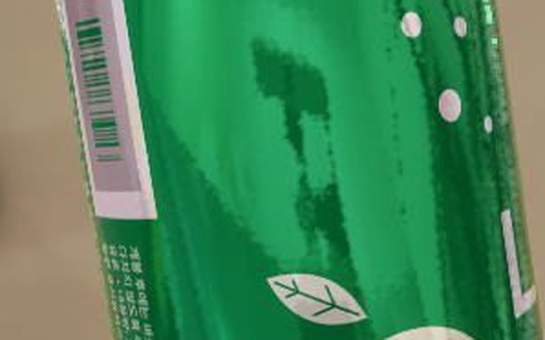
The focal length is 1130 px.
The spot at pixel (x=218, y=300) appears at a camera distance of twelve centimetres.
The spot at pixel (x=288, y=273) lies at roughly eleven centimetres from the camera.
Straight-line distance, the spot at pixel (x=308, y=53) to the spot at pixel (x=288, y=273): two centimetres.
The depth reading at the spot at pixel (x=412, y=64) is twelve centimetres.
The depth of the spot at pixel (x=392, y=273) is twelve centimetres.
